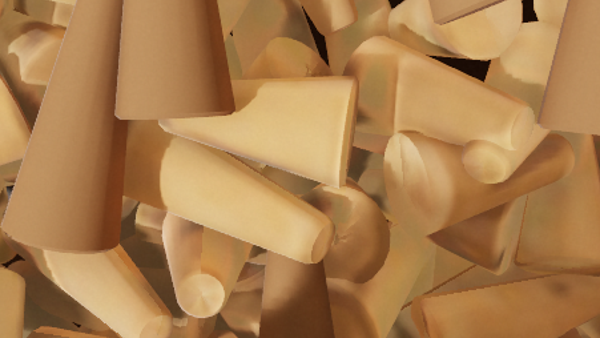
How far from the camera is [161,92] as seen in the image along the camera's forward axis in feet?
0.314

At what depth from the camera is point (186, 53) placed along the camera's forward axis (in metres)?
0.096

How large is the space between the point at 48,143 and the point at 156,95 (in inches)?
0.71

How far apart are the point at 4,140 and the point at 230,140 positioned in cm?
3.5

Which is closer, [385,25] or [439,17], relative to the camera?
[439,17]

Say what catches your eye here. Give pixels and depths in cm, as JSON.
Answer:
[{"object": "brown cone", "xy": [289, 313], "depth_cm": 10.9}]

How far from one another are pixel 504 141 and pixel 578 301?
39mm

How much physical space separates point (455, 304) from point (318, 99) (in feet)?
0.151

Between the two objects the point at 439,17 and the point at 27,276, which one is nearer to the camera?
the point at 439,17

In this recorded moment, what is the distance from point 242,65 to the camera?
0.143 metres

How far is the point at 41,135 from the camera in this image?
10.1 cm

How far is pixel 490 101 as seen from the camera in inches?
4.20

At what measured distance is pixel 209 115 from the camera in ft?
0.323

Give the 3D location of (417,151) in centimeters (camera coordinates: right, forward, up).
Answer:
(1.8, 11.1, 0.3)

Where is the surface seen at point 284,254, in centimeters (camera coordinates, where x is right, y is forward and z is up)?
(-0.2, 10.9, -1.3)

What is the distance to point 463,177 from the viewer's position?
11.2 centimetres

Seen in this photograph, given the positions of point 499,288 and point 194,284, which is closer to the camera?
point 194,284

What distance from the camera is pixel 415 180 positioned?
112 millimetres
